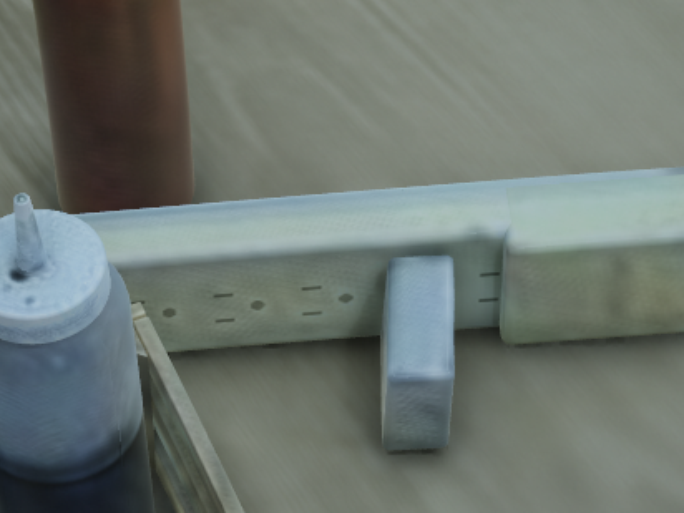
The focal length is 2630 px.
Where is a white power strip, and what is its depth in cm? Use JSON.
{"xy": [545, 263], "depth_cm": 84.4}
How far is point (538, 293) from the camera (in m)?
0.855
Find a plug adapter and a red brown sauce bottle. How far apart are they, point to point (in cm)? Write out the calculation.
Plug adapter: at (410, 299), depth ≈ 83.5 cm
Red brown sauce bottle: at (125, 148), depth ≈ 87.5 cm
Difference across the image ≈ 10.5 cm
Depth difference = 87.5 − 83.5 = 4.0 cm
Total distance = √(difference across the image² + depth difference²) = √(10.5² + 4.0²) = 11.2 cm
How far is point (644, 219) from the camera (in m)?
0.844
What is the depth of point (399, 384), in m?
0.818
